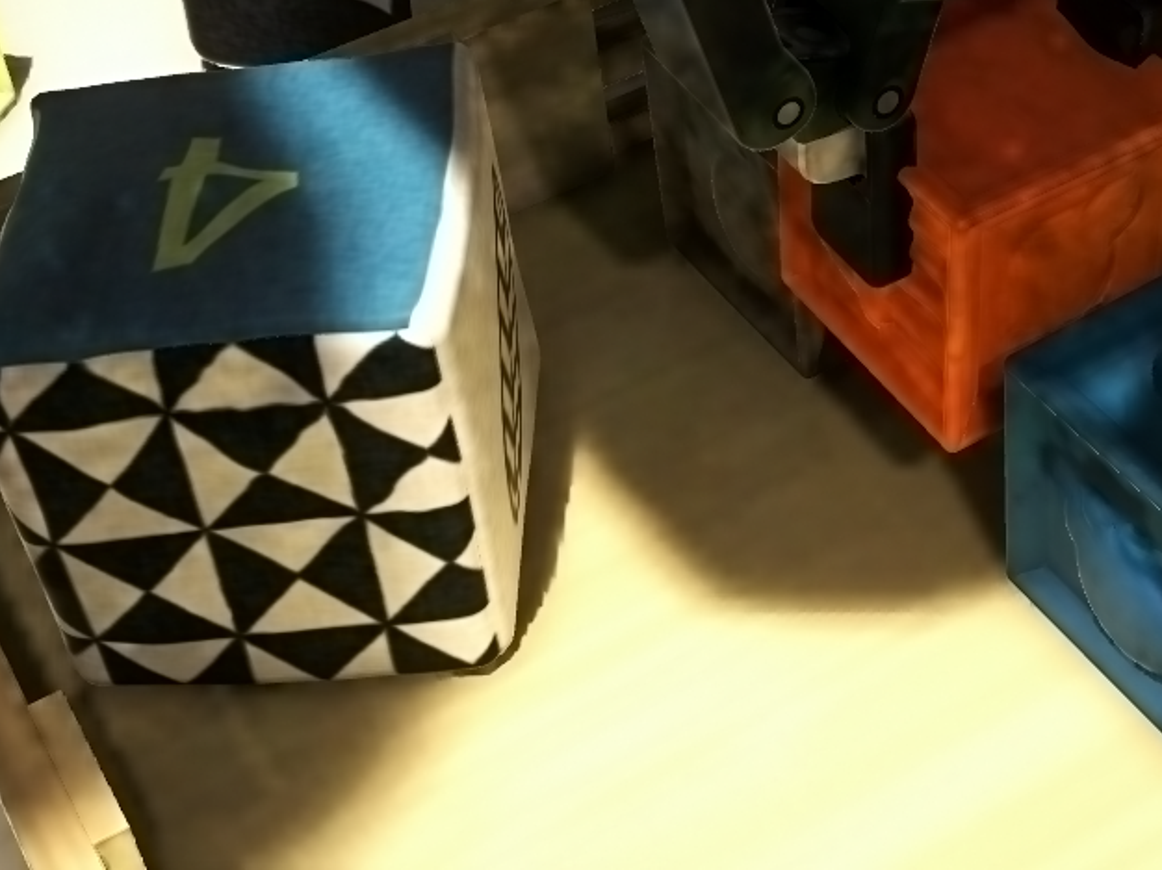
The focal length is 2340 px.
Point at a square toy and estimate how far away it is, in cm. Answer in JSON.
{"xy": [314, 362], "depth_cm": 36.0}
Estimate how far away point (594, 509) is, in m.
0.432
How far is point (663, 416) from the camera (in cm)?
45.0
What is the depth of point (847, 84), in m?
0.359
